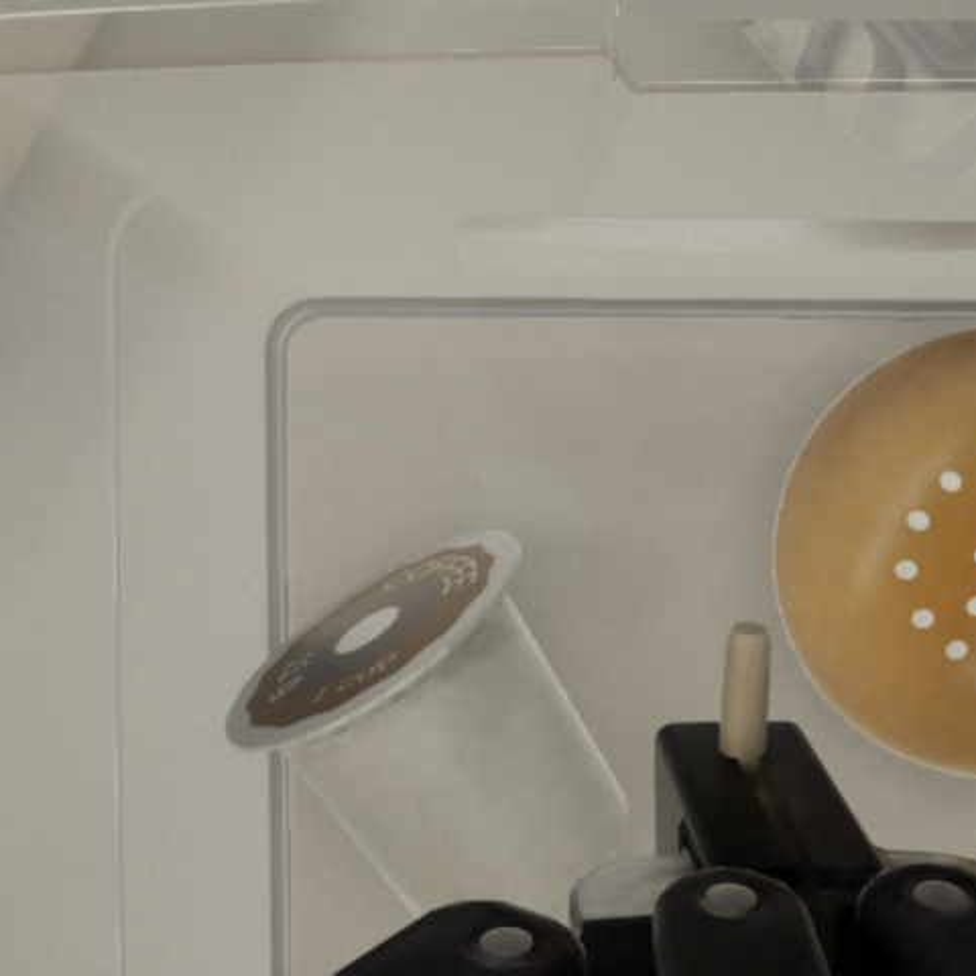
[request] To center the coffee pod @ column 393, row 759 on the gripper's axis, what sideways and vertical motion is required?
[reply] 1.4 inches to the left; 0.5 inches down
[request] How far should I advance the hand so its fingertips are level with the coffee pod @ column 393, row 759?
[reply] ~1.6 inches
